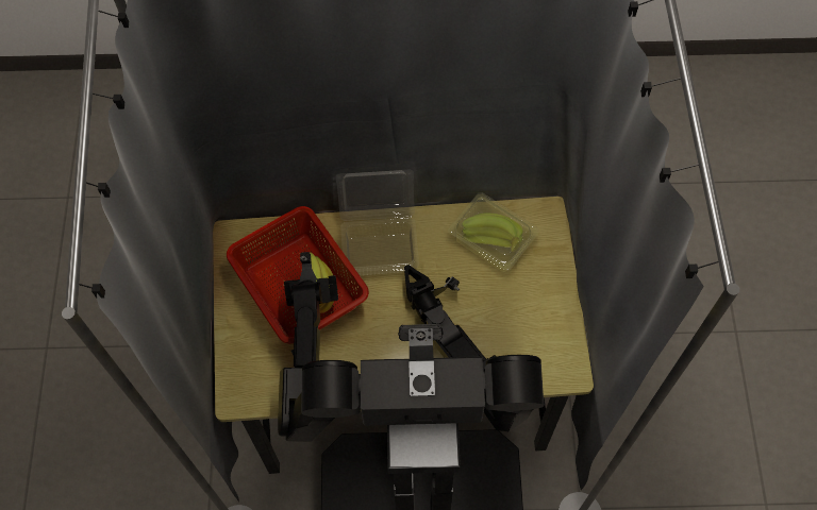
Width-wise, the clear plastic clamshell container at 487,227 comes in at 0.21 metres.
The red plastic basket at 232,257 is at a depth of 2.77 metres.
The actual distance between the clear plastic clamshell container at 487,227 and the red plastic basket at 232,257 is close to 0.70 metres.
The estimated depth of the clear plastic clamshell container at 487,227 from the camera is 2.82 metres.
